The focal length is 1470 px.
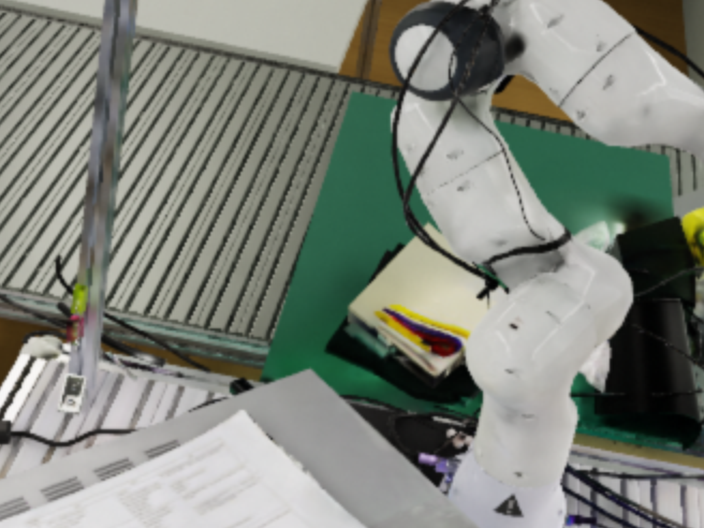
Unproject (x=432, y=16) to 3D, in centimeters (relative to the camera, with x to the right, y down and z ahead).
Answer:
(8.1, -24.9, 146.3)

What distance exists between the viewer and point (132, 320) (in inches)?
85.00

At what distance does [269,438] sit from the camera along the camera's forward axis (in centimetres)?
147.7

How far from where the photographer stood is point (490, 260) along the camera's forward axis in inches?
62.52

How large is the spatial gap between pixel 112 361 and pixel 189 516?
649 millimetres

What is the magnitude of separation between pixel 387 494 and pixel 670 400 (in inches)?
29.01

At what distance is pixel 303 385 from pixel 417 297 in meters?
0.582

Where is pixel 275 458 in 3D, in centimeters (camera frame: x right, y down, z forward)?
(-7.4, 18.9, 145.1)

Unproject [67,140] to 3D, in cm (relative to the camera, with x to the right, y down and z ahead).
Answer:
(-48.7, -21.3, 254.7)

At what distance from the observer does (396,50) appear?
1488mm

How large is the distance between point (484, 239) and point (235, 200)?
37.88 inches

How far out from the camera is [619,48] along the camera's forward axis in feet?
4.752

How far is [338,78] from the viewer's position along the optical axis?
9.483ft

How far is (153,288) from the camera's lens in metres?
2.223

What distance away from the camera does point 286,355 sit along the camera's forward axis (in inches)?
83.66

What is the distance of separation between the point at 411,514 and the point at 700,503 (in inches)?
24.95

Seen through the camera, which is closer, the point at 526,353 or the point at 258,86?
the point at 526,353

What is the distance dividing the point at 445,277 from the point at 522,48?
74.7 centimetres

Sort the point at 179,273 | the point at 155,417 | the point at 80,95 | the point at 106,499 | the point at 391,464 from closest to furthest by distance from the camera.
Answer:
the point at 106,499 → the point at 391,464 → the point at 155,417 → the point at 179,273 → the point at 80,95

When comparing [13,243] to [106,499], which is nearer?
[106,499]

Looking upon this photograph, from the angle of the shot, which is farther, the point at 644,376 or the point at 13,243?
the point at 13,243

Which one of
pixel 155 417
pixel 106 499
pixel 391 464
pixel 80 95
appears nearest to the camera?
pixel 106 499

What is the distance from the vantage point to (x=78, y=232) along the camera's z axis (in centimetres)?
231.9
